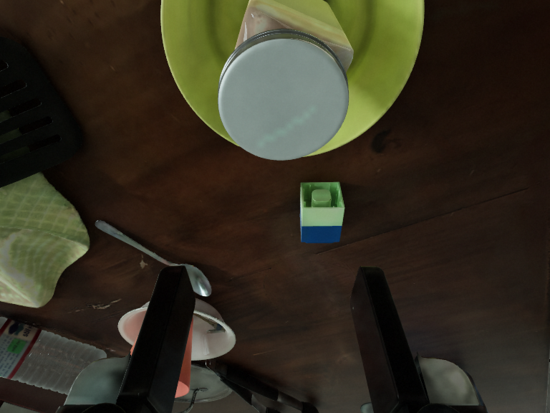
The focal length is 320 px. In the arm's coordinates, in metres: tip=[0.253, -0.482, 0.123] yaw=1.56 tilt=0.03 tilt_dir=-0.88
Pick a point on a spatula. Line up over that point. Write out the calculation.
Spatula: at (18, 61)
Going straight down, the gripper lands at: (278, 90)
Offset right in the picture ≈ -0.160 m
Offset up in the picture ≈ 0.018 m
Picture right, in the arm's axes = (cos(yaw), sin(yaw)) = (cos(1.56), sin(1.56)) = (0.011, 1.000)
Picture up, in the arm's axes = (-sin(yaw), cos(yaw)) = (-1.000, 0.011)
Move = offset right * picture right + offset up * picture up = -0.160 * (0.011, 1.000) + 0.018 * (-1.000, 0.011) = (-0.020, -0.160) m
Target = tip + move = (0.253, -0.482) + (-0.020, -0.160) = (0.233, -0.642) m
Distance to move = sqrt((-0.020)^2 + (-0.160)^2) = 0.161 m
Lined up already (within 0.02 m)? 0.161 >= 0.02, so no
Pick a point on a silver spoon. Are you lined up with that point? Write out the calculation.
Silver spoon: at (198, 276)
Going straight down, the gripper lands at: (278, 90)
Offset right in the picture ≈ -0.085 m
Offset up in the picture ≈ -0.206 m
Picture right, in the arm's axes = (cos(yaw), sin(yaw)) = (cos(1.56), sin(1.56)) = (0.011, 1.000)
Picture up, in the arm's axes = (-sin(yaw), cos(yaw)) = (-1.000, 0.011)
Move = offset right * picture right + offset up * picture up = -0.085 * (0.011, 1.000) + (-0.206) * (-1.000, 0.011) = (0.205, -0.087) m
Target = tip + move = (0.253, -0.482) + (0.205, -0.087) = (0.458, -0.569) m
Distance to move = sqrt(0.205^2 + (-0.087)^2) = 0.223 m
Lined up (within 0.02 m)? 0.223 >= 0.02, so no
